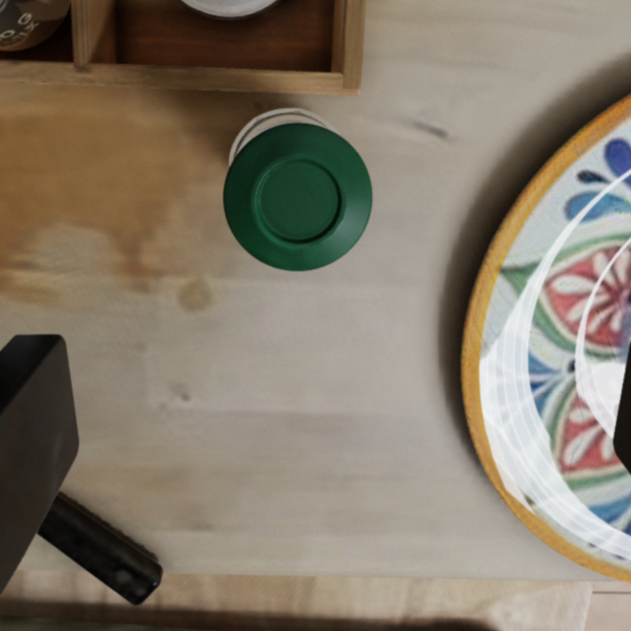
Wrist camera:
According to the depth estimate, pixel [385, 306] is thirty-one centimetres from the camera.
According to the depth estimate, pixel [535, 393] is thirty-one centimetres from the camera.
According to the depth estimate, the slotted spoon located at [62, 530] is thirty-two centimetres from the camera.
